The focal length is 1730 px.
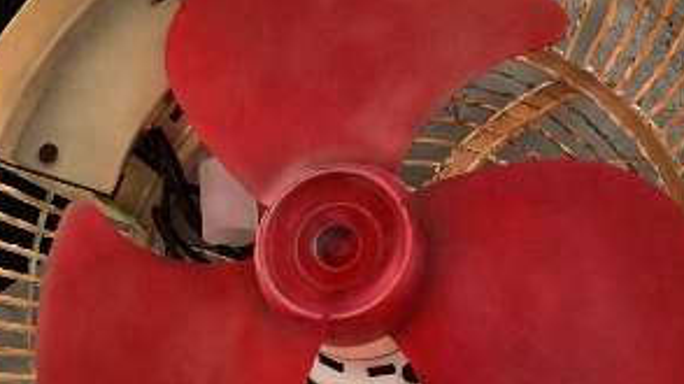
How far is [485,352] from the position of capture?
0.68 m

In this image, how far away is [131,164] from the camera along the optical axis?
83.9 cm

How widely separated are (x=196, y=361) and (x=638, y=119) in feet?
0.76

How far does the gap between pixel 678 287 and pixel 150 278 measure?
8.67 inches

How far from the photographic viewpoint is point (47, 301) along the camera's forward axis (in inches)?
29.45

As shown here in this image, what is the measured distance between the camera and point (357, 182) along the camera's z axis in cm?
70.1

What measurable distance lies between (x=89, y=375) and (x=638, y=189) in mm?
240

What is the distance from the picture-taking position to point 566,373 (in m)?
0.67

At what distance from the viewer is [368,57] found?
0.73 m

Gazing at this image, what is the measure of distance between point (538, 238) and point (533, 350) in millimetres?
43

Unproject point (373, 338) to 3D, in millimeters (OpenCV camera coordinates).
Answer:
(13, 59, 696)

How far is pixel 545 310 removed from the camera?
674 millimetres

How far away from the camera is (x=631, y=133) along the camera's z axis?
788 millimetres

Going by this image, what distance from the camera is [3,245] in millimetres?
802

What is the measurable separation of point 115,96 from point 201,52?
0.258 ft

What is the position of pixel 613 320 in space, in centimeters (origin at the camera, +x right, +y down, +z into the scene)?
(10.3, 4.9, 66.7)

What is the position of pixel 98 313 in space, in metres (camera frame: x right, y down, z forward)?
(-0.104, 0.052, 0.737)
